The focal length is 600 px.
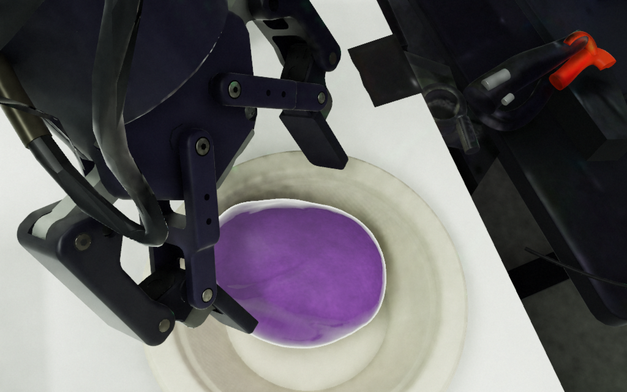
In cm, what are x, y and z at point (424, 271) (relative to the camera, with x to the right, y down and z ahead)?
(5.7, 3.9, 30.6)

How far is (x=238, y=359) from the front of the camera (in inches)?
12.20

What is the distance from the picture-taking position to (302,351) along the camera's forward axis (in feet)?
1.032

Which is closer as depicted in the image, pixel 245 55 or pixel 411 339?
pixel 245 55

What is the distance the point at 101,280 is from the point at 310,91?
0.119 m

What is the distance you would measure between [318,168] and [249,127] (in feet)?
0.289

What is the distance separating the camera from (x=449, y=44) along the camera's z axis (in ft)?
1.496

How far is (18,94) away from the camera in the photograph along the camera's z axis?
0.156m

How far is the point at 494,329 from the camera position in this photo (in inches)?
12.77

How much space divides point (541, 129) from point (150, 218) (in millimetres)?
346

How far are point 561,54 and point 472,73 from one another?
0.069 metres

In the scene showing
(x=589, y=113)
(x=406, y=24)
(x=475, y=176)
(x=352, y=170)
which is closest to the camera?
(x=352, y=170)

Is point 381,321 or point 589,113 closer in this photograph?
point 381,321

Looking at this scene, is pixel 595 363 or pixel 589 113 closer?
pixel 589 113

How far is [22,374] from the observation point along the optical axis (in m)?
0.306

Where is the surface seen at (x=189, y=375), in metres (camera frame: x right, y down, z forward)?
(-0.057, 0.083, 0.276)

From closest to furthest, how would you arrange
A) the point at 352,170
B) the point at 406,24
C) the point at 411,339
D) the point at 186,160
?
the point at 186,160, the point at 411,339, the point at 352,170, the point at 406,24

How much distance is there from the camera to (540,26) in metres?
0.457

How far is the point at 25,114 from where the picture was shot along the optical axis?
0.510 ft

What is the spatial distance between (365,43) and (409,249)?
0.158m

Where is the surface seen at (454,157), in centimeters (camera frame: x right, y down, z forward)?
(10.5, -2.9, 44.6)

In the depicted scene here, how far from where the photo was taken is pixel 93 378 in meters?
0.307

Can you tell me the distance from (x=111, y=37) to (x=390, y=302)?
25.5 cm
